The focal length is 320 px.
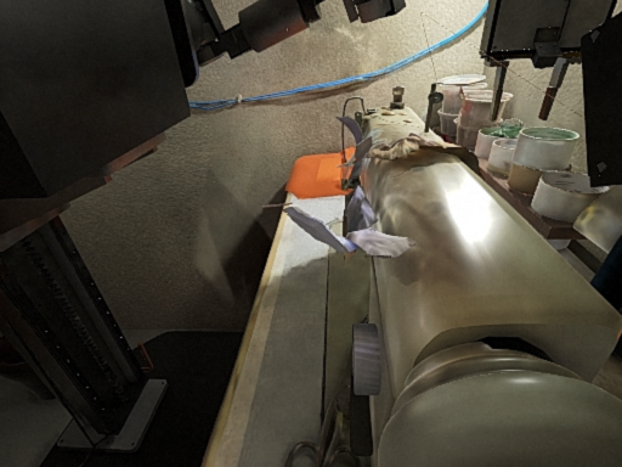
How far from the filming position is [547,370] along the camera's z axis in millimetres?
109

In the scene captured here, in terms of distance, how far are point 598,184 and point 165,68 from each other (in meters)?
0.525

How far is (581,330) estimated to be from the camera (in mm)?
125

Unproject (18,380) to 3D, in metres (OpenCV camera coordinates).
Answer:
(-0.970, 0.486, 1.059)

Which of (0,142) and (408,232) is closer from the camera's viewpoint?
(408,232)

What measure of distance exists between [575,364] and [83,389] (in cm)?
78.3

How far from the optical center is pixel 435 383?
117mm

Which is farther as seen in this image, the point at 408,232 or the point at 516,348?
the point at 408,232

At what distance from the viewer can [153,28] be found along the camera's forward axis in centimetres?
44.4

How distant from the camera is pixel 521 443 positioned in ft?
0.284

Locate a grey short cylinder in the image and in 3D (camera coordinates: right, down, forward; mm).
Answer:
[361,336], at (33, 67, 209)

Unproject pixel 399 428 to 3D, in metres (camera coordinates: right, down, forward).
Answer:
(0.030, 0.067, 0.110)

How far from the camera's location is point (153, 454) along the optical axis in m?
0.711

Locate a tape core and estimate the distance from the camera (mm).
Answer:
[557,151], 489 mm

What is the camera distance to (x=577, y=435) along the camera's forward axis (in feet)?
0.279

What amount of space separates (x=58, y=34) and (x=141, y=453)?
2.653 ft

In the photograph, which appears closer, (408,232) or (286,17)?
(408,232)

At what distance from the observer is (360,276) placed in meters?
0.486

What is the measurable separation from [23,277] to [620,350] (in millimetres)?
844
